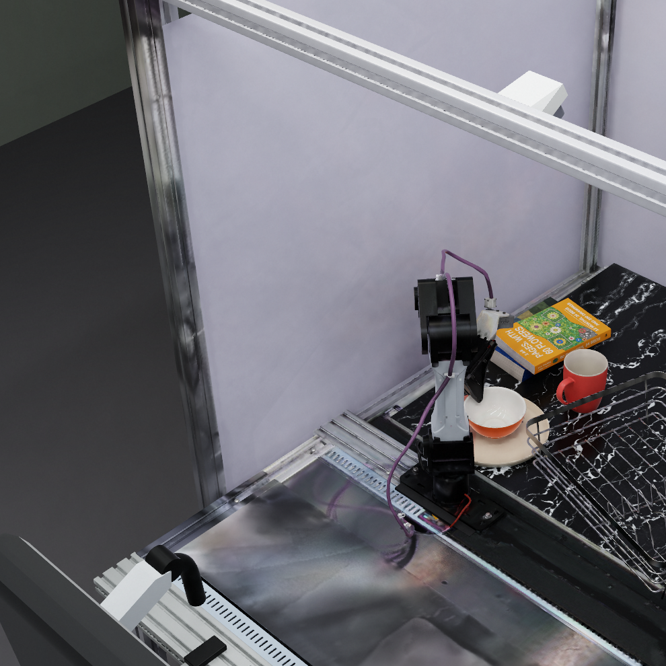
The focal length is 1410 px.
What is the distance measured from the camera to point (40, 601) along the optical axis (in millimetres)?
1550

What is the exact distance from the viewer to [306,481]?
257.6cm

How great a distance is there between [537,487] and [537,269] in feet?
2.085

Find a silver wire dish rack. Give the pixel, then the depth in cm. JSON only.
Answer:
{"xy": [567, 408], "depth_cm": 254.1}

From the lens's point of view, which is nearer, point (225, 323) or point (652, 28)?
point (225, 323)

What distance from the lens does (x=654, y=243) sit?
9.791 ft

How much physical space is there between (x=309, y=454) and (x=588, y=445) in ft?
1.718

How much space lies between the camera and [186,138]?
2.150m

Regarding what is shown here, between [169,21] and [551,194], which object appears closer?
[169,21]

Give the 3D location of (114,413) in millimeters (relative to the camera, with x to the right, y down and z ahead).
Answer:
(-615, 226, 3950)

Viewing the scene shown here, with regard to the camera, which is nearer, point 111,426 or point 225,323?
point 225,323

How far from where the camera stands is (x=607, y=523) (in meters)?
2.454

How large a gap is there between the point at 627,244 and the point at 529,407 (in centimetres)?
54.2

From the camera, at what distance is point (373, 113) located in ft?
7.956

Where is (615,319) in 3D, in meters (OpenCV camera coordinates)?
(0.587, -0.027, 2.917)

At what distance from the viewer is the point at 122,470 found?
148.00 inches

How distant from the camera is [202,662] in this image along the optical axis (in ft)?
7.333

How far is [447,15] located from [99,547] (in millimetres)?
1728
